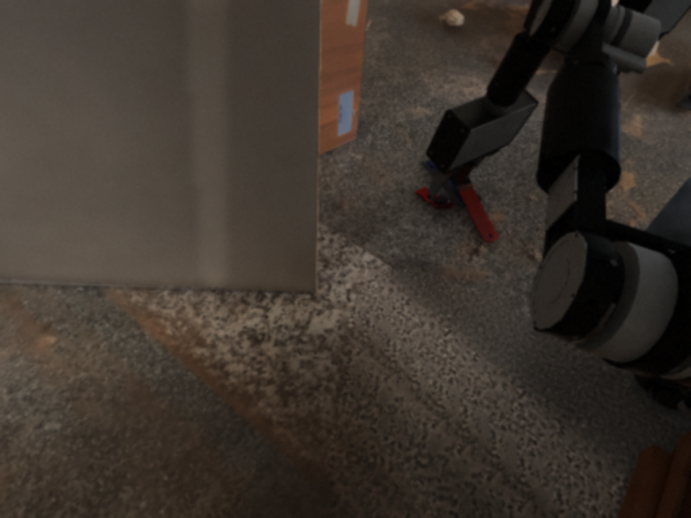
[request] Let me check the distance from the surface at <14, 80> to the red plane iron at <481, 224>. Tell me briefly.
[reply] Estimated: 25.2 inches.
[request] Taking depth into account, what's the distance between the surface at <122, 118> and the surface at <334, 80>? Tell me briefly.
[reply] They're about 15.5 inches apart.
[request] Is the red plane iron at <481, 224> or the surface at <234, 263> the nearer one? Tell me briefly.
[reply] Going with the surface at <234, 263>.
